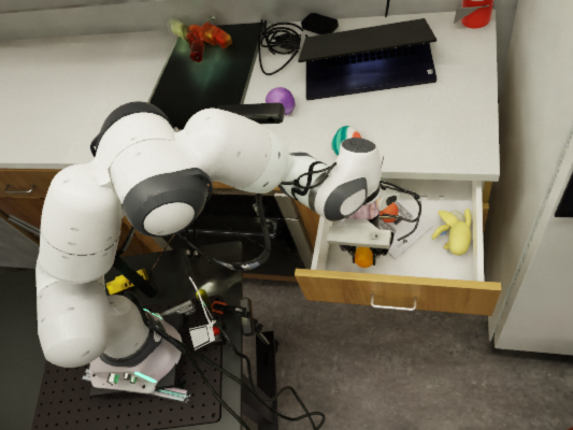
Operator: Measure the straight-line distance from the surface at 221,23 to the surface at 360,264. (Unit: feet) Leave out the unit.
Robot: 3.3
Operator: Identify the one closer to the camera: the surface at 49,18 or the red cylinder at 477,9.
Robot: red cylinder at 477,9
Operator: Next, the distance between the yellow toy at 461,235 and the surface at 49,18. (Unit: feet) Leave out the unit.
Robot: 5.3
Operator: Which is closest to the camera between the surface at 564,51 and the surface at 360,264?
Robot: surface at 564,51
Operator: what depth is the yellow toy at 461,235 at
(Unit: feet) Leave out the unit.
Robot: 3.8
Operator: How far into the scene is the surface at 208,312, counting from the camera? (Unit: feet) Leave out the unit.
Robot: 3.8
Operator: How far away from the viewer does the surface at 221,23 sit? (Unit: feet) Leave out the unit.
Robot: 5.5
Operator: Tell me the distance between the camera and the surface at 32,15. (Unit: feet) Leave out the unit.
Robot: 5.9
